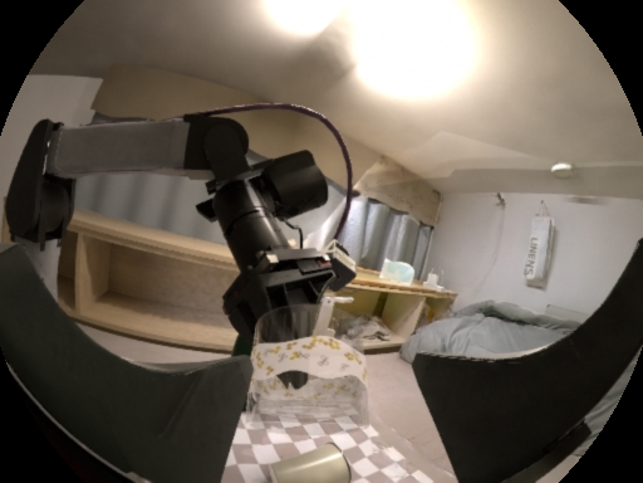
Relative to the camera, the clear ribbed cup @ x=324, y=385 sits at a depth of 94 millimetres.
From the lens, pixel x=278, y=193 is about 239 millimetres away.
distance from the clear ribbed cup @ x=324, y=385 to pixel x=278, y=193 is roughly 193 millimetres
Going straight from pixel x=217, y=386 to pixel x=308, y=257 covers 151 millimetres.
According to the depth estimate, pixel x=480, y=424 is 47 millimetres from the camera.
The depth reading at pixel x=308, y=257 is 211 millimetres.
